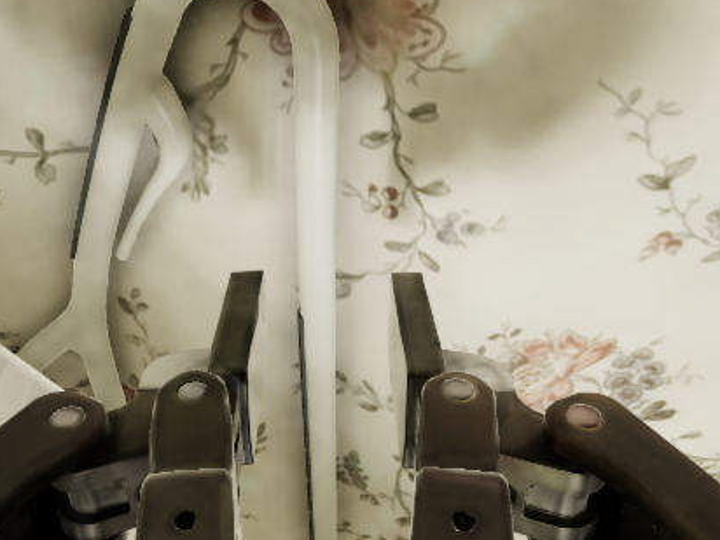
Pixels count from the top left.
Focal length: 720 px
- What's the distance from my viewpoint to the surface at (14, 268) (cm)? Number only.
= 21.4
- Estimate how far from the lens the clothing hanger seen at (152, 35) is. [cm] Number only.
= 15.5
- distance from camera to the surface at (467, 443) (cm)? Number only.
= 10.6
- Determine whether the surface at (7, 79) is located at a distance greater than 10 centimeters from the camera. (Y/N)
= Y
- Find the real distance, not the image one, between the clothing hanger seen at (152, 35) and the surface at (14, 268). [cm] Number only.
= 9.7
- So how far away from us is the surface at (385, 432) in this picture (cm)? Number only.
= 24.2
